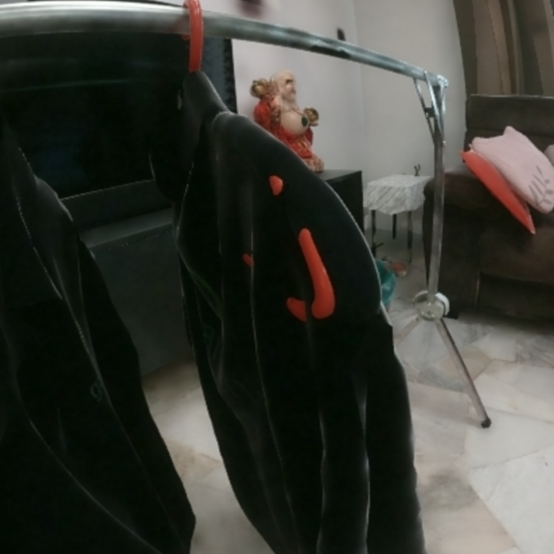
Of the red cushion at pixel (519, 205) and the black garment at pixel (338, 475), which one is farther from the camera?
red cushion

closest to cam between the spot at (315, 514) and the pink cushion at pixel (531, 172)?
spot at (315, 514)

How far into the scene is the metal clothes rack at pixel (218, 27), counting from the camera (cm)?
21.4

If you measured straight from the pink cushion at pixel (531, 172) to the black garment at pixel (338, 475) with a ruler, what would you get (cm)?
124.0

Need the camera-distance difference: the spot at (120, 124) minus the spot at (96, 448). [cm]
57.5

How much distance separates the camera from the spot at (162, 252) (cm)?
74.4

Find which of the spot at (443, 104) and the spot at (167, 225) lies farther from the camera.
spot at (167, 225)

